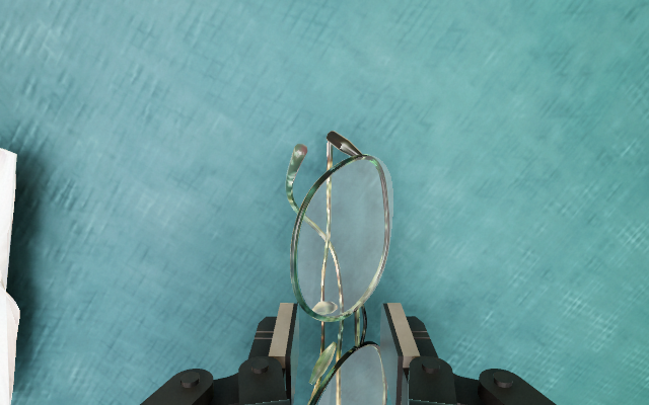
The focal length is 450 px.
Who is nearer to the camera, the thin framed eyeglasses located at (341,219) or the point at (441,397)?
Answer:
the point at (441,397)
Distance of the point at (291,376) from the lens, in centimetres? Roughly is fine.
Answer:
roughly 14 cm
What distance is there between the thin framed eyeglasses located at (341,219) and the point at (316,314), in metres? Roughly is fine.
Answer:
roughly 0.03 m
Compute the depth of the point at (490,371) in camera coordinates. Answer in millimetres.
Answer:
roughly 127 mm
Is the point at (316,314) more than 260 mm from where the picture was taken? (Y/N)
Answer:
N
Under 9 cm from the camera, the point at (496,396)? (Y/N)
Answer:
N
